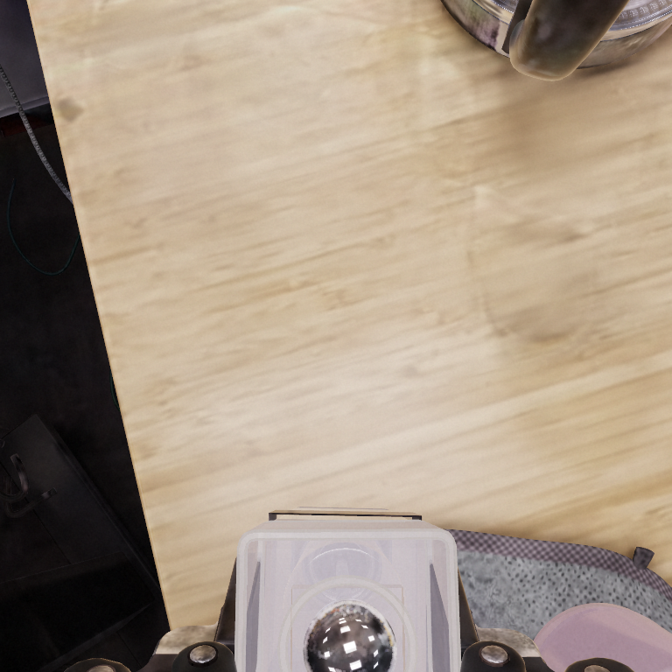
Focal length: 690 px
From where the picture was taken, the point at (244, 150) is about 14.7 inches away.
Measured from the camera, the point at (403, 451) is 13.3 inches away.
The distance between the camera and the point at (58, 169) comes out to 46.2 inches.
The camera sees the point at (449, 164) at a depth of 14.7 inches.
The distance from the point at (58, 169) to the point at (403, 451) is 40.7 inches.
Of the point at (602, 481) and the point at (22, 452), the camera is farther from the point at (22, 452).
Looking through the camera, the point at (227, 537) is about 12.9 inches away.
